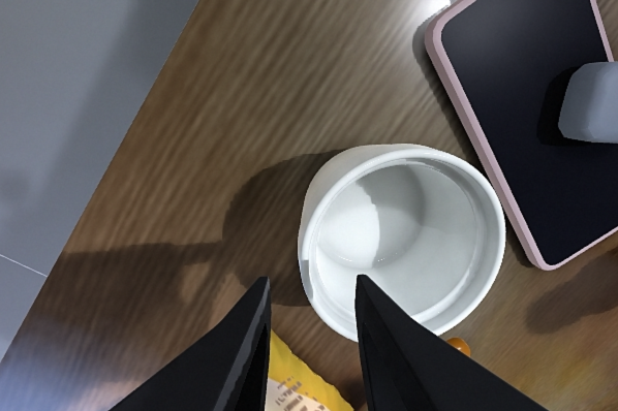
Question: How far off is the small rounded grey block from the hand's fingertips (mm)?
Answer: 154 mm.

Question: closest to fingertips? the surface at x=277, y=208 / the surface at x=80, y=272
Answer: The nearer one: the surface at x=277, y=208.

